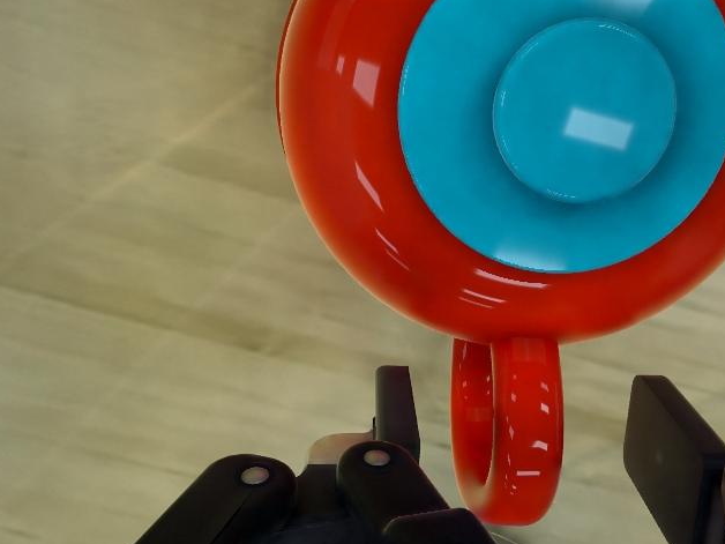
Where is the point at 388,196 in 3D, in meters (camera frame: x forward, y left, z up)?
(0.140, -0.005, 0.013)

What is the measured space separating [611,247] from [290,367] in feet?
0.41

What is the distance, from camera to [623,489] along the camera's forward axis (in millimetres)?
249

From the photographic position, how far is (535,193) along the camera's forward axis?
133 mm

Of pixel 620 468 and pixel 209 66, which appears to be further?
pixel 620 468

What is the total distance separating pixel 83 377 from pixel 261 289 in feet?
0.20

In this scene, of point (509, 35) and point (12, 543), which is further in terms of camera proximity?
point (12, 543)

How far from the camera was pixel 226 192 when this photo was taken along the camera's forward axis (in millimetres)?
225

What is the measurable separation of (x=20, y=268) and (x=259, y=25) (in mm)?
98

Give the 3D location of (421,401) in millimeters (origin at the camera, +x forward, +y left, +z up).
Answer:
(241, -18, -39)

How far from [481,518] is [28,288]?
5.80 inches

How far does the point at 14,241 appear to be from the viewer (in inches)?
9.02

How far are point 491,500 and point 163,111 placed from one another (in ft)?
0.45

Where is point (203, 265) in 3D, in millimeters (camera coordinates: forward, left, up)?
(231, 46, 2)

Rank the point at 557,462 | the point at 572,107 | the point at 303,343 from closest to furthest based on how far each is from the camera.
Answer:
the point at 572,107 → the point at 557,462 → the point at 303,343

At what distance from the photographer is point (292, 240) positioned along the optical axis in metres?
0.23

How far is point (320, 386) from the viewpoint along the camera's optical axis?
240 millimetres

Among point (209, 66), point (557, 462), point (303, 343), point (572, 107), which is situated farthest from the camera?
point (303, 343)

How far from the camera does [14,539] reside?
0.25 m

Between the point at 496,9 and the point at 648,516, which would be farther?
the point at 648,516

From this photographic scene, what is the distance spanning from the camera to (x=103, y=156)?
223mm

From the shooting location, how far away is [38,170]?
0.22 m
